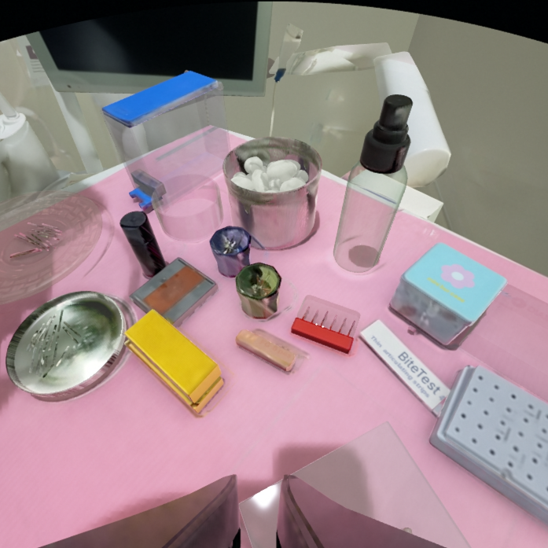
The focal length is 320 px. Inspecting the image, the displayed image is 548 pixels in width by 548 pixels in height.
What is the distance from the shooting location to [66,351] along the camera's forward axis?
0.689ft

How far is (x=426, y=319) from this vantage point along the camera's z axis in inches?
8.26

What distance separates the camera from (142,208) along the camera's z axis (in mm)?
290

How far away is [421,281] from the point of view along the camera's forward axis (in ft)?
0.660

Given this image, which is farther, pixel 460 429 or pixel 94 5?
pixel 460 429

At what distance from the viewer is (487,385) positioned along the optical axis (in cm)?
18.0

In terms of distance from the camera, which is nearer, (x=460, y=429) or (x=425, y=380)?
(x=460, y=429)

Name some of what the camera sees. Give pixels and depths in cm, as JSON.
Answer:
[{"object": "clear blue-lidded dispenser box", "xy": [182, 142], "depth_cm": 27.5}, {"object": "light blue square box", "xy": [450, 287], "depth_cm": 19.8}, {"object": "light grey bur block", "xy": [500, 454], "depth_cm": 16.0}, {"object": "white articulating paper booklet", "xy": [432, 389], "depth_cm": 19.4}, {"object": "round metal dish", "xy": [98, 329], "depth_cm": 22.1}, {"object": "yellow box", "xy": [143, 338], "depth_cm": 19.3}]

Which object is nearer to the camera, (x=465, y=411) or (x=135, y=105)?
(x=465, y=411)

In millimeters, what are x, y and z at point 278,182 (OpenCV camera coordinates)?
(4, -73, 250)

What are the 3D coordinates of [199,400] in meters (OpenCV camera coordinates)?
(-0.043, 0.072, 0.185)

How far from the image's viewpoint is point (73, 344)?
0.215m

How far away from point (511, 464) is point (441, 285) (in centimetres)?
9.5

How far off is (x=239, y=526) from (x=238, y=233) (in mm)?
196

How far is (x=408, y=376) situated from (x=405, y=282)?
0.190ft

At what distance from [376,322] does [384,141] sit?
0.116 m

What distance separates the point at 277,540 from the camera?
2.80 inches

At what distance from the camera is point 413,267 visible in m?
0.208
